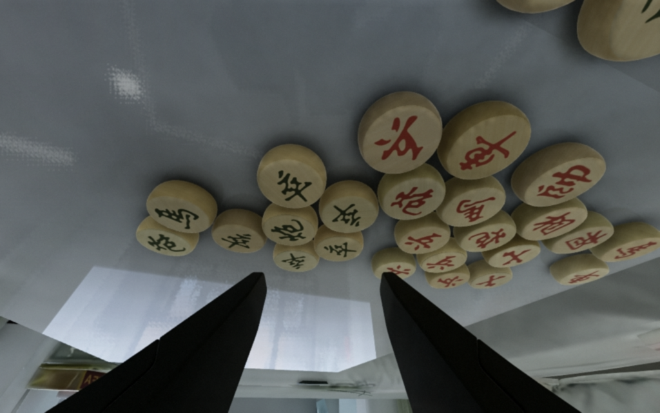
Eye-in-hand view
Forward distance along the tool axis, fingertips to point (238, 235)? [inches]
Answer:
2.3
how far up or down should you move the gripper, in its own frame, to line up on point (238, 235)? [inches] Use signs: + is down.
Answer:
0.9
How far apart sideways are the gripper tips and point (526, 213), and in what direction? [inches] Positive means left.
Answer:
-5.0
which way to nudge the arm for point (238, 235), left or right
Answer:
left
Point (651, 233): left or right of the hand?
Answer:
right
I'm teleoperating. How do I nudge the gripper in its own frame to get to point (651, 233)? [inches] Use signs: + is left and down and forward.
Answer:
-8.7, 0.9, 2.5
